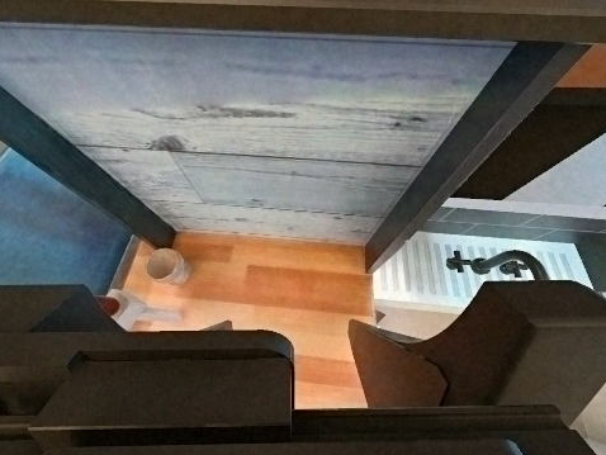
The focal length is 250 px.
Relative to the camera, is the pale wooden stick at pixel (173, 317) nearer than the pale wooden block at pixel (131, 301)?
No

Next, the distance between the pale wooden stick at pixel (173, 317) and the pale wooden egg cup at pixel (157, 271).
71mm

For pixel (260, 382) and the pale wooden egg cup at pixel (157, 271), which is farther from the camera?
The pale wooden egg cup at pixel (157, 271)

